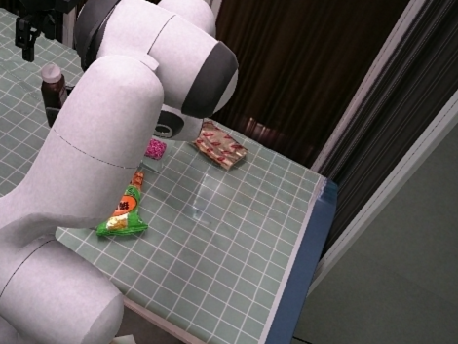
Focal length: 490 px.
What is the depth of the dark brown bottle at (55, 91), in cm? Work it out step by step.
True size: about 5.6 cm
Edge pixels: (42, 94), (66, 90)
Apparent size = sqrt((66 - 42)^2 + (94 - 90)^2) = 24 px
Depth = focal length * true size / apparent size = 490 * 5.6 / 24 = 114.3 cm
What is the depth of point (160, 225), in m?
1.132
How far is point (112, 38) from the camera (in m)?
0.574
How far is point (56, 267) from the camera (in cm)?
56.9
